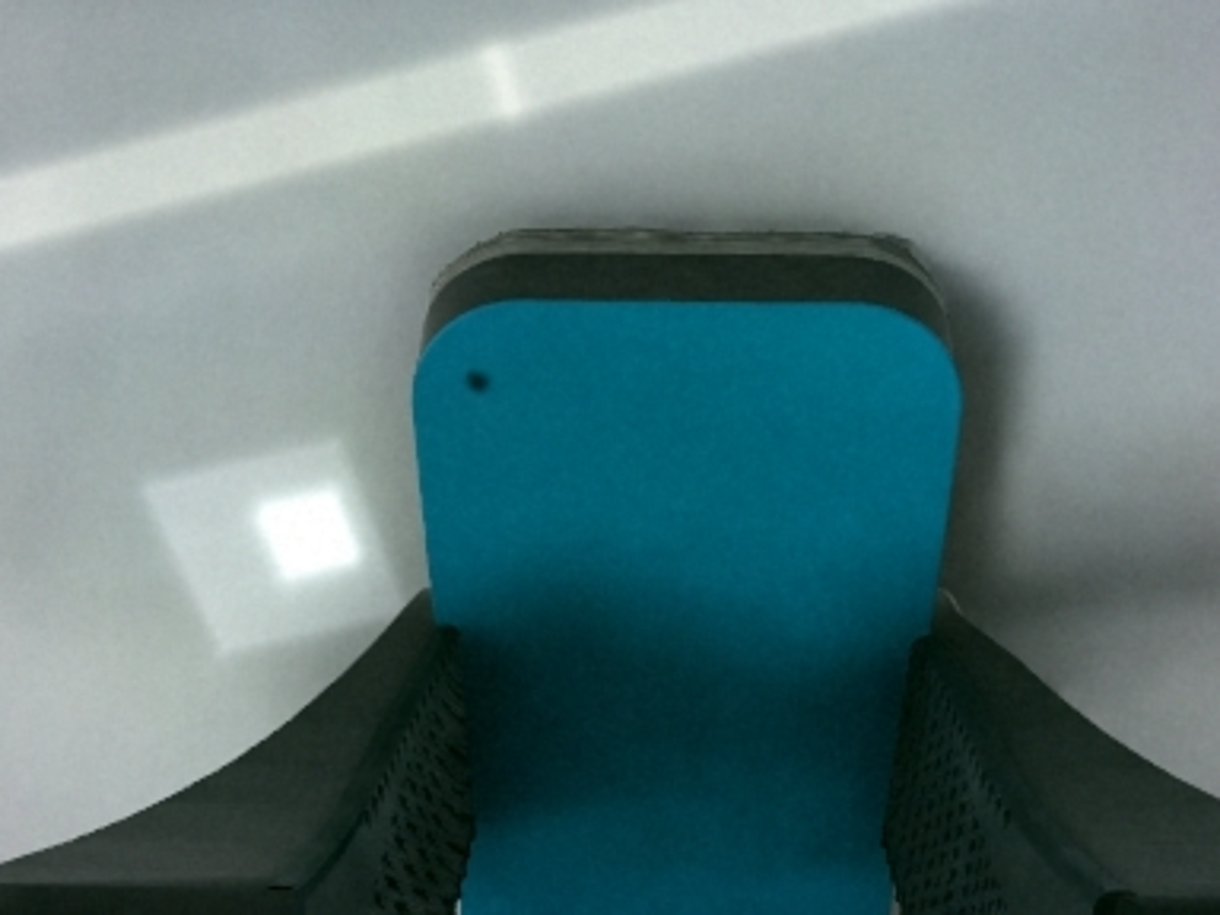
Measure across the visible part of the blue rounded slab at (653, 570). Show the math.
Real size ~ 4.8 cm
Opposite edges: (429, 570), (939, 570)
Size in pixels = 939 - 429 = 510 px
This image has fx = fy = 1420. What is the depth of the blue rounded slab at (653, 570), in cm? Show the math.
Depth = focal length * real size / size in pixels = 1420 * 4.8 / 510 = 13.4 cm
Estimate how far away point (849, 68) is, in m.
0.132
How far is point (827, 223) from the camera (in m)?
0.139
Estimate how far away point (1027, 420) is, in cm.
14.8
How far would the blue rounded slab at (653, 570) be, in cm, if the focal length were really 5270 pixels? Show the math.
Depth = focal length * real size / size in pixels = 5270 * 4.8 / 510 = 49.6 cm
